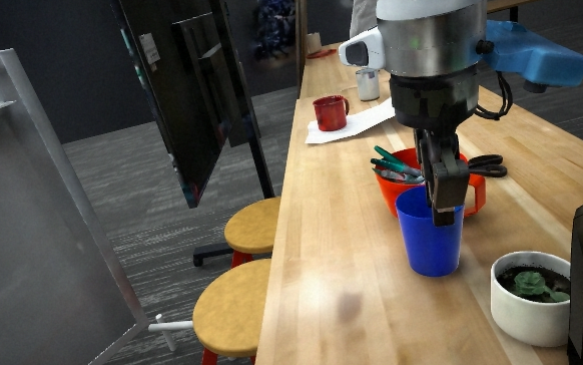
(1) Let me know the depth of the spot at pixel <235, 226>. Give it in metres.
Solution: around 1.4 m
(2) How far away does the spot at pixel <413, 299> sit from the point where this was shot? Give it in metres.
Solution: around 0.5 m
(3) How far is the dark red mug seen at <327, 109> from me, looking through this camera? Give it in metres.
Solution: around 1.0 m
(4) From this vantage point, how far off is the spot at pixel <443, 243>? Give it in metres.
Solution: around 0.5 m
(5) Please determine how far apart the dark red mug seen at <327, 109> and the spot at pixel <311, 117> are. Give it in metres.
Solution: around 0.2 m
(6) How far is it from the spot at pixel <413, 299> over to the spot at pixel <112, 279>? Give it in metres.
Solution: around 1.3 m
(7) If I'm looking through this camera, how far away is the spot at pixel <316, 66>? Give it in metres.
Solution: around 2.1 m
